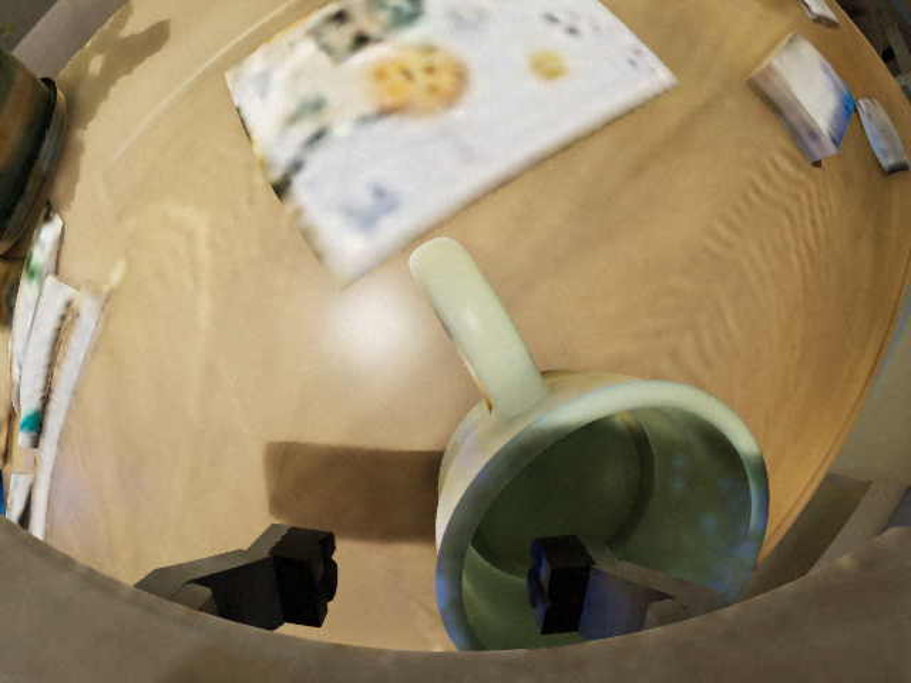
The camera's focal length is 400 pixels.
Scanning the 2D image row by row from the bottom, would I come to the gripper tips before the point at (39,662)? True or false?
False

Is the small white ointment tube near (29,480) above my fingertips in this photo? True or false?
True

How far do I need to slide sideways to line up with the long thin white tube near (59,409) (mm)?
Left: 235 mm

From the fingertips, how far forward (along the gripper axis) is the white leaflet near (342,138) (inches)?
Approximately 3.0 in

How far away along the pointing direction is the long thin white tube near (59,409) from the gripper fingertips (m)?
Approximately 0.076 m

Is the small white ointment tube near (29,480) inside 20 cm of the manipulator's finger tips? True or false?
False

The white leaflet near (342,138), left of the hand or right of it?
Left

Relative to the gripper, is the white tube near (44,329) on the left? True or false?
True

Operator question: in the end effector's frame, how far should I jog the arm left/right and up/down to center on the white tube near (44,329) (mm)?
Left: 239 mm and up: 60 mm

